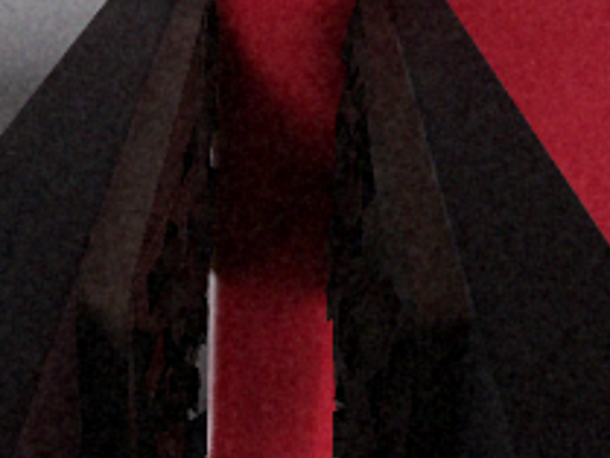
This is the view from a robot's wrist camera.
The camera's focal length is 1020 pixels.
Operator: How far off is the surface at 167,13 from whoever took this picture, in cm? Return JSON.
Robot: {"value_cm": 6.8}
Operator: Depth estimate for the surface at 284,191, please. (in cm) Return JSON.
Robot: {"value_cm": 8.1}
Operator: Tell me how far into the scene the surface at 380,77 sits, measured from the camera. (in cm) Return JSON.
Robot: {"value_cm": 6.1}
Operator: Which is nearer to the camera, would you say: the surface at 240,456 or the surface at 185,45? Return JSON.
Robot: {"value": "surface at 185,45"}
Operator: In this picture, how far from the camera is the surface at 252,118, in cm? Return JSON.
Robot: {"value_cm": 7.7}
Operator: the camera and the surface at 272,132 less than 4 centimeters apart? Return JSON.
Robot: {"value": false}
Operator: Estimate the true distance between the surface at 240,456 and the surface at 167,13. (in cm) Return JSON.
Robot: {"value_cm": 4.4}
